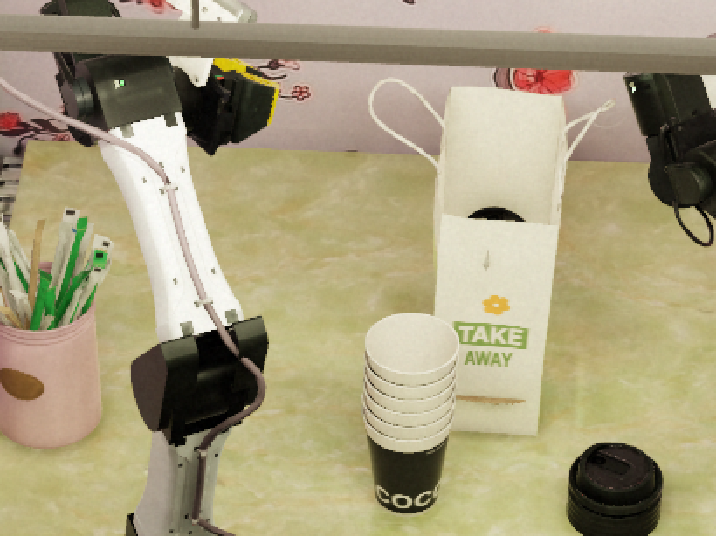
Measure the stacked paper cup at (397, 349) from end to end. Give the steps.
Real size ~ 8.7 cm
Endpoints: (364, 349), (458, 349)
Size in the image = 458 - 364 = 94 px
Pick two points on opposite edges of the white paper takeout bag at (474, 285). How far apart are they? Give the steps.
Real size ~ 34.0 cm
Endpoints: (461, 430), (493, 87)
Size in the image = sqrt((493 - 461)**2 + (430 - 87)**2) = 344 px
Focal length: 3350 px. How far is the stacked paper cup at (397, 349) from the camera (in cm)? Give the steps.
Depth = focal length * real size / size in the image = 3350 * 8.7 / 94 = 310.1 cm
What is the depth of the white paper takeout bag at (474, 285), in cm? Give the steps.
Depth = focal length * real size / size in the image = 3350 * 34.0 / 344 = 331.1 cm
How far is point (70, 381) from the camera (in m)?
3.243
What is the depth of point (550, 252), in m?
3.154
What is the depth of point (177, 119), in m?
2.724
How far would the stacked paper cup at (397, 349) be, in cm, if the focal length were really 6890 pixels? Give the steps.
Depth = focal length * real size / size in the image = 6890 * 8.7 / 94 = 637.7 cm
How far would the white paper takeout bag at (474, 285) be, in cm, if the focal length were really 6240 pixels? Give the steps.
Depth = focal length * real size / size in the image = 6240 * 34.0 / 344 = 616.7 cm
